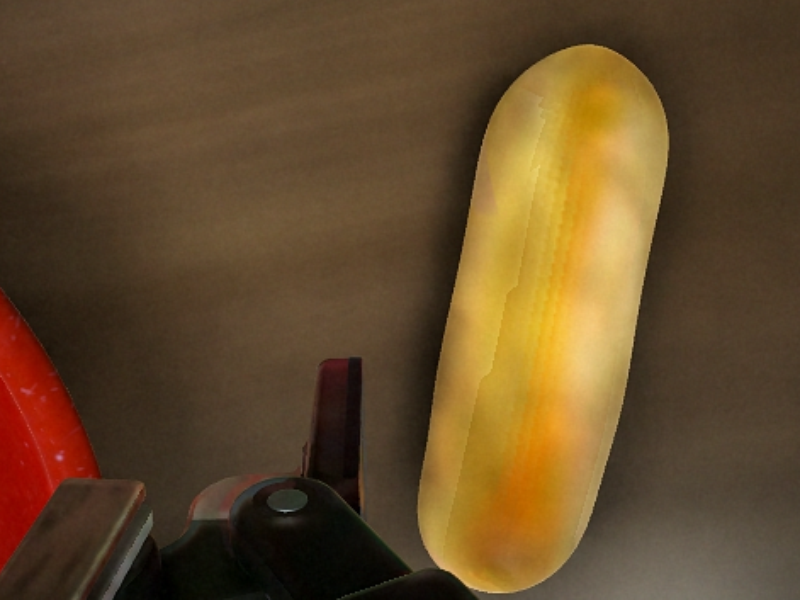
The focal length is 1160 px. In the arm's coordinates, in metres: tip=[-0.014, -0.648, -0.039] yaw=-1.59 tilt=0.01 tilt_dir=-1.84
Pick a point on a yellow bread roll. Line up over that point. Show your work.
Yellow bread roll: at (518, 459)
Where the gripper would land: (569, 334)
Gap right in the image ≈ -0.008 m
Gap up in the image ≈ -0.023 m
Image right, in the arm's axes = (cos(yaw), sin(yaw)) = (cos(-1.59), sin(-1.59)) = (-0.019, -1.000)
Image up, in the arm's axes = (-sin(yaw), cos(yaw)) = (1.000, -0.019)
Move = gap right × image right + gap up × image up = -0.008 × (-0.019, -1.000) + (-0.023) × (1.000, -0.019) = (-0.023, 0.008) m
Target = tip + move = (-0.014, -0.648) + (-0.023, 0.008) = (-0.037, -0.640) m
Distance to move = √((-0.023)² + 0.008²) = 0.024 m
Already lined up (within 0.02 m)? 0.024 ≥ 0.02, so no
